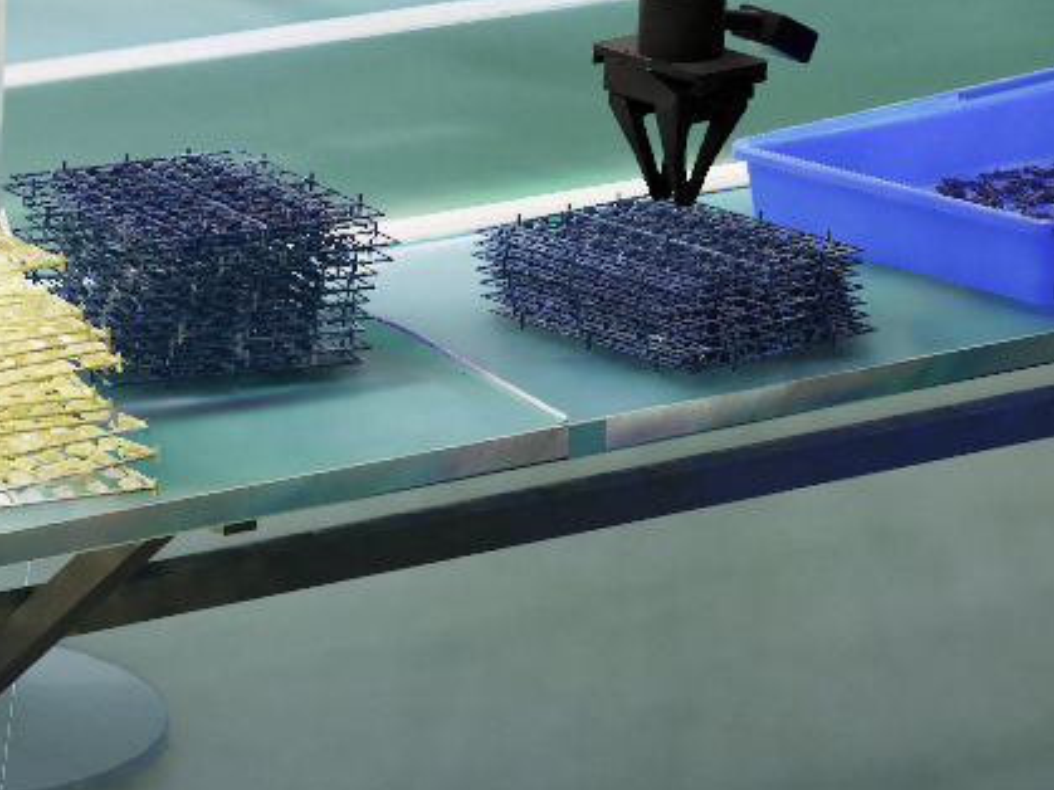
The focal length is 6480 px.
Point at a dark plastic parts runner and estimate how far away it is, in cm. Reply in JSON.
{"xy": [182, 182], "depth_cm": 418.4}
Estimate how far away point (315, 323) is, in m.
4.103
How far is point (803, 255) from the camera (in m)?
4.226
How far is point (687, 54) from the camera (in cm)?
416.2
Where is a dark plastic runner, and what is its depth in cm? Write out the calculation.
Location: (542, 235)
Edges: (485, 226), (822, 260)
Size in the image = sqrt((822 - 485)^2 + (260 - 226)^2) = 339 px
True size: about 22.6 cm
Distance from the camera = focal length * true size / size in the image = 6480 * 22.6 / 339 = 432.0 cm
